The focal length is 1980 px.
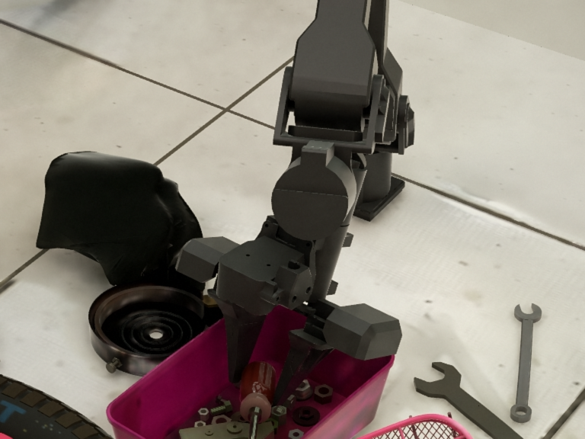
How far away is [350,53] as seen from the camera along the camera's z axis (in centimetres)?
151.7

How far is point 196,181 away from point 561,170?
1.159 feet

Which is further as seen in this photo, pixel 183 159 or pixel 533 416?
pixel 183 159

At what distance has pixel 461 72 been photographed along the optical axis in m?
2.066

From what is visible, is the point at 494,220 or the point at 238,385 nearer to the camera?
the point at 238,385

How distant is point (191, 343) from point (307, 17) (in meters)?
0.643

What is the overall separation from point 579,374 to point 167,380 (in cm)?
35.5

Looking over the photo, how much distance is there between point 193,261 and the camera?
5.186 feet

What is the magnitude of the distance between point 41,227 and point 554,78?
607 mm

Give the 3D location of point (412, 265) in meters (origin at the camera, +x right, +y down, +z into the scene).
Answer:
(0.109, 0.042, 1.799)

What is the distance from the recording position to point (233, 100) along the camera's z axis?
6.615ft

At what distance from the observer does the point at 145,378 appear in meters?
1.567

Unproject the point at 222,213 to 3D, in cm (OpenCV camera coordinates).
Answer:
(-6.5, -0.5, 185.9)

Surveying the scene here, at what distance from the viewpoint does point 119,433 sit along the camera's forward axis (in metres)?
1.530

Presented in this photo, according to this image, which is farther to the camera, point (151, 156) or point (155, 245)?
point (151, 156)

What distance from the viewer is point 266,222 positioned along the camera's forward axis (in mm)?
1542

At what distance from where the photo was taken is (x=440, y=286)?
177.5cm
